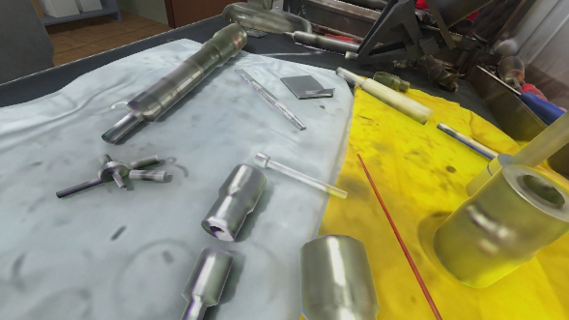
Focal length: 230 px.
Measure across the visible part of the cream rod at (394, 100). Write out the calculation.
Actual size ≈ 11.8 cm
Endpoints: (336, 71), (430, 118)
Apparent size = √((430 − 336)² + (118 − 71)²) = 105 px
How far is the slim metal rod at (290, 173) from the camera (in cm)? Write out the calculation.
Actual size ≈ 6.1 cm
Endpoints: (255, 156), (345, 199)
Apparent size = √((345 − 255)² + (199 − 156)²) = 100 px
Distance = focal length × actual size / apparent size = 230 × 6.1 / 100 = 14.0 cm
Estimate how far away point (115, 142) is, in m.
0.14
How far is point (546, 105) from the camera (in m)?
0.24
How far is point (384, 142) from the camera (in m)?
0.19
